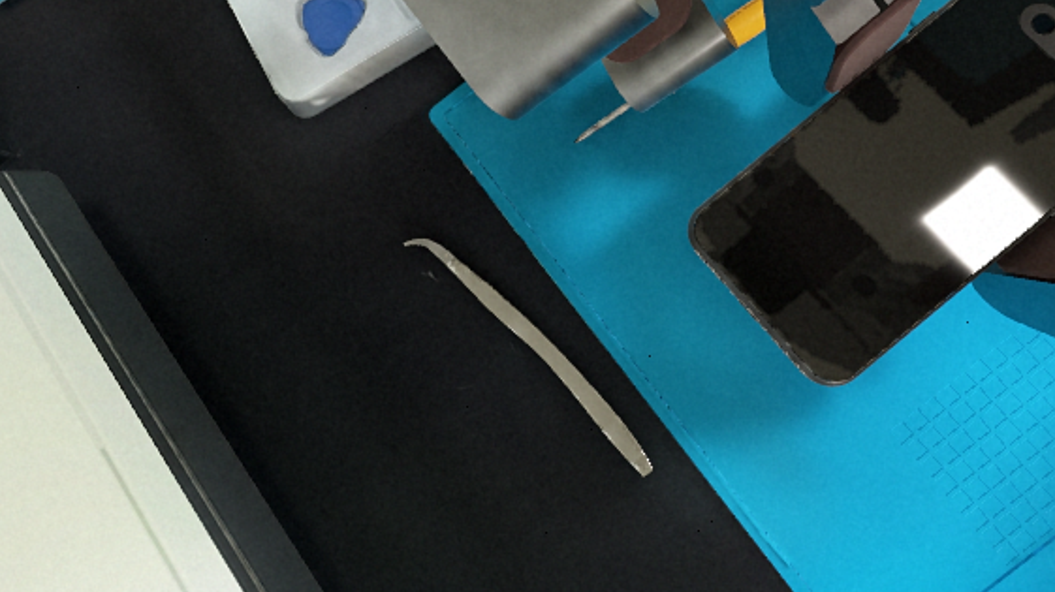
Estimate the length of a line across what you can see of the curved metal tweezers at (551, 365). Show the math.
Physical size ≈ 13.2 cm
Edge pixels: (421, 238), (646, 457)
Size in pixels = √((646 - 421)² + (457 - 238)²) = 314 px
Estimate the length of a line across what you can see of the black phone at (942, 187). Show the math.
Physical size ≈ 6.6 cm
Edge pixels: (853, 80), (1000, 257)
Size in pixels = √((1000 - 853)² + (257 - 80)²) = 230 px
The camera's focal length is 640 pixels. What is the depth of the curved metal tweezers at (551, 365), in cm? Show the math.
Distance = focal length × physical size / size in pixels = 640 × 13.2 / 314 = 26.9 cm
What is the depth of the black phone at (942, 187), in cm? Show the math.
Distance = focal length × physical size / size in pixels = 640 × 6.6 / 230 = 18.4 cm
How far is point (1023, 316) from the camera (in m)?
0.194
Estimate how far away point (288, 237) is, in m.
0.298
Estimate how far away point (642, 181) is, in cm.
27.9
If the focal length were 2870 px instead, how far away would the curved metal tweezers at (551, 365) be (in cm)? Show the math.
Distance = focal length × physical size / size in pixels = 2870 × 13.2 / 314 = 120.6 cm
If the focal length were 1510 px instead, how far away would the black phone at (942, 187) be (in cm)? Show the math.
Distance = focal length × physical size / size in pixels = 1510 × 6.6 / 230 = 43.3 cm
